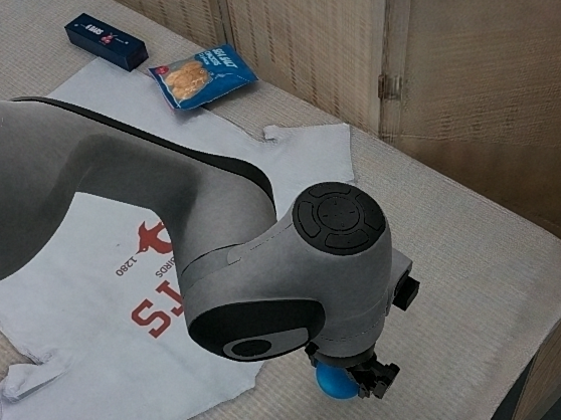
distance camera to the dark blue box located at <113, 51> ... 110.8 cm
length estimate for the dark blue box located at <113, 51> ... 16.8 cm
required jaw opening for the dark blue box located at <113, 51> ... 6.1 cm
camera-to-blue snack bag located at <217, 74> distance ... 104.4 cm
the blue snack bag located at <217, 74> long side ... 15.9 cm
